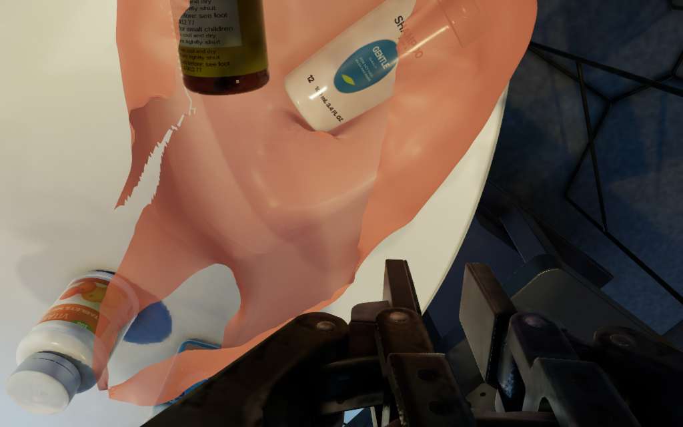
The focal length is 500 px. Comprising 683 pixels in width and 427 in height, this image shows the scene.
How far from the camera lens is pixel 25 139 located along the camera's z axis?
335 mm

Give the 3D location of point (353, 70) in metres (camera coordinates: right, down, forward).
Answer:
(0.007, -0.081, 0.280)

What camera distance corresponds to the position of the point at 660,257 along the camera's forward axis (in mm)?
1644

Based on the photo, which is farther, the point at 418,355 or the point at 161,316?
the point at 161,316

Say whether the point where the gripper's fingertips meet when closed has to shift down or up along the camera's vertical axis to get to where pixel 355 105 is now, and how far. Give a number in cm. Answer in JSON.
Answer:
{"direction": "up", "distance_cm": 8.9}

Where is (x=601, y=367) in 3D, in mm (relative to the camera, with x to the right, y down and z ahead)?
(60, 36, 116)

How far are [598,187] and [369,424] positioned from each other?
36.58 inches

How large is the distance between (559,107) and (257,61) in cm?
133.0

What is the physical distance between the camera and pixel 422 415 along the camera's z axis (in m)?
0.083

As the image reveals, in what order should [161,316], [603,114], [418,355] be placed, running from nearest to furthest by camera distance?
[418,355] < [161,316] < [603,114]

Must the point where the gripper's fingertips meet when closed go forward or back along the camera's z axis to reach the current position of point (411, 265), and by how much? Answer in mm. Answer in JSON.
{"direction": "forward", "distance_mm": 208}

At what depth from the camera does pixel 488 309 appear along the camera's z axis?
137mm

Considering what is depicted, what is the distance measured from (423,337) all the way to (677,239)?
1838 millimetres

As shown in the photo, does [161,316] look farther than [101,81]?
Yes

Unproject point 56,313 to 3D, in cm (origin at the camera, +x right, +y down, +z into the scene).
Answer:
(-19.3, 6.7, 33.7)

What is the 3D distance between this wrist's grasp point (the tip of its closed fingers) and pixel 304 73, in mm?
168

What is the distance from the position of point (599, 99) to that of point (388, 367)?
1.516m

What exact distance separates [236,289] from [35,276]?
15.7 centimetres

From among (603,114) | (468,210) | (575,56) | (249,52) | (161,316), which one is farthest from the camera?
(603,114)

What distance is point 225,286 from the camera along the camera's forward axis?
15.30 inches

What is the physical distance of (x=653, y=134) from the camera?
1.441 m

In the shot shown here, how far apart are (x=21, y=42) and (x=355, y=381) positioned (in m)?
0.310

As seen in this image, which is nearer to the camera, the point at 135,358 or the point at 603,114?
the point at 135,358

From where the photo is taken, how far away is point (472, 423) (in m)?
0.081

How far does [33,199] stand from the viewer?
356 millimetres

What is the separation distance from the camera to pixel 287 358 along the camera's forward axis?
0.104 meters

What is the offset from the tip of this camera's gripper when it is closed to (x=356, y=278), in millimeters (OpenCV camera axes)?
(-19, 24, 214)
